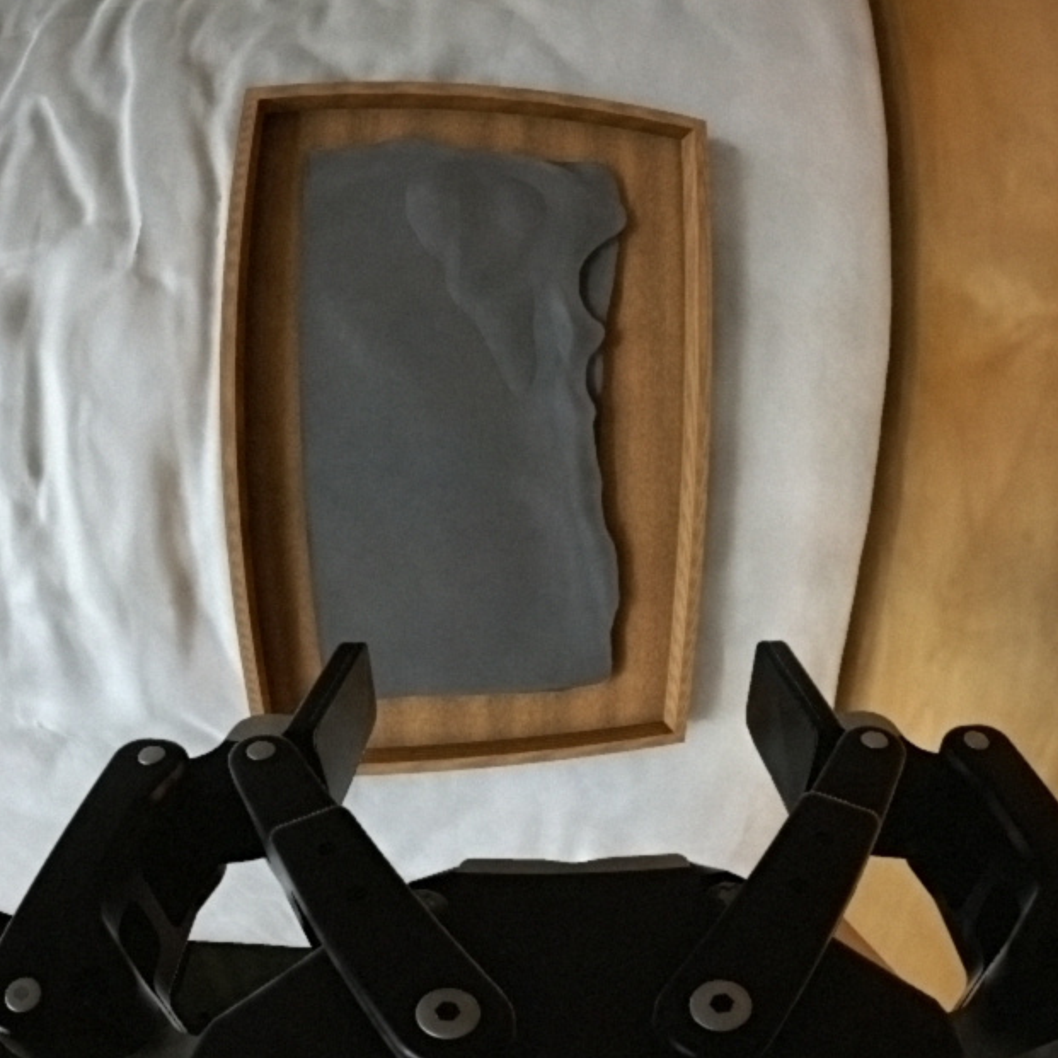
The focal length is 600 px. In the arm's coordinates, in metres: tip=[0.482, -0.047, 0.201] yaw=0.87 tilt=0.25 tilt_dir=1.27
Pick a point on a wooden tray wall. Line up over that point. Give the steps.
Wooden tray wall: at (576, 106)
Where the gripper would land: (475, 529)
Offset right in the picture ≈ 0.052 m
Offset up in the picture ≈ 0.227 m
Picture right, in the arm's axes = (cos(yaw), sin(yaw)) = (cos(0.87), sin(0.87)) = (0.645, 0.764)
Picture up, in the arm's axes = (-sin(yaw), cos(yaw)) = (-0.764, 0.645)
Move = offset right × picture right + offset up × picture up = 0.052 × (0.645, 0.764) + 0.227 × (-0.764, 0.645) = (-0.140, 0.186) m
Goal = tip + move = (0.482, -0.047) + (-0.140, 0.186) = (0.342, 0.139) m
Length of the move = √((-0.140)² + 0.186²) = 0.233 m
Already lined up (within 0.02 m)? 0.233 ≥ 0.02, so no
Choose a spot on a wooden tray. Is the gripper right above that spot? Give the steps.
Wooden tray: at (643, 285)
Where the gripper would land: (475, 529)
Offset right in the picture ≈ 0.093 m
Offset up in the picture ≈ 0.130 m
Picture right, in the arm's axes = (cos(yaw), sin(yaw)) = (cos(0.87), sin(0.87)) = (0.645, 0.764)
Picture up, in the arm's axes = (-sin(yaw), cos(yaw)) = (-0.764, 0.645)
Move = offset right × picture right + offset up × picture up = 0.093 × (0.645, 0.764) + 0.130 × (-0.764, 0.645) = (-0.039, 0.155) m
Goal = tip + move = (0.482, -0.047) + (-0.039, 0.155) = (0.443, 0.108) m
Length of the move = √((-0.039)² + 0.155²) = 0.160 m
Lined up (within 0.02 m)? 0.160 ≥ 0.02, so no
